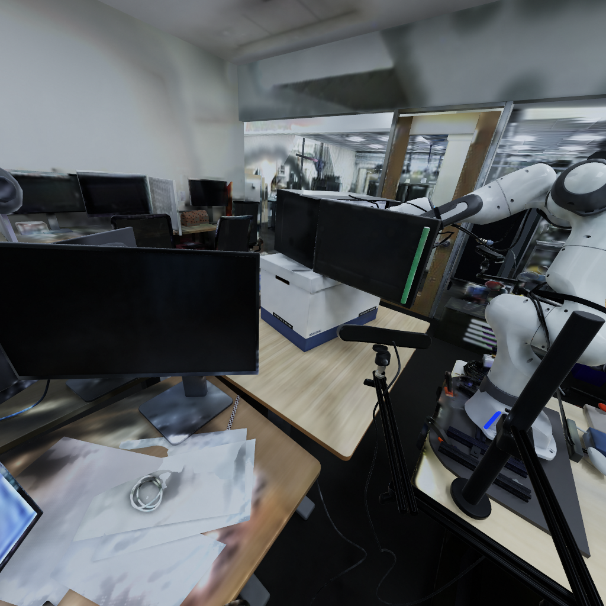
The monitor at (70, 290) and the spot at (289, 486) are 668 mm apart.
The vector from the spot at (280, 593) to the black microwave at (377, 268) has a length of 1262 mm.
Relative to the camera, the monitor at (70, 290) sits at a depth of 539 mm.
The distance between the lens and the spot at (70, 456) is 625 mm.
